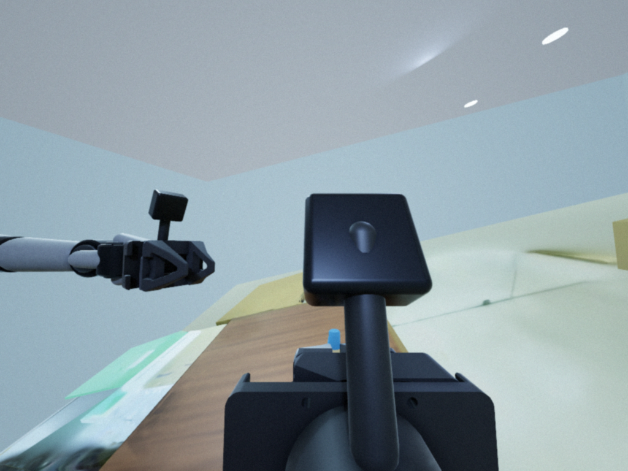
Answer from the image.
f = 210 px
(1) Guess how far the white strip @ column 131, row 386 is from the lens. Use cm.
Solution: 45.3
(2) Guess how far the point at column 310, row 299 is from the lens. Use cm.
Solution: 7.1
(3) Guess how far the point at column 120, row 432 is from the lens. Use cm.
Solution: 36.7
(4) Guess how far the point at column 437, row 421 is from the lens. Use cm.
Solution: 7.8
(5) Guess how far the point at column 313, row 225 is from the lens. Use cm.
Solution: 7.5
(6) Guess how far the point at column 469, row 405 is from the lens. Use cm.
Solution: 7.8
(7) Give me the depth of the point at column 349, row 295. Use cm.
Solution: 6.6
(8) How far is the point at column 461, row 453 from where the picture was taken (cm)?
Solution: 7.7
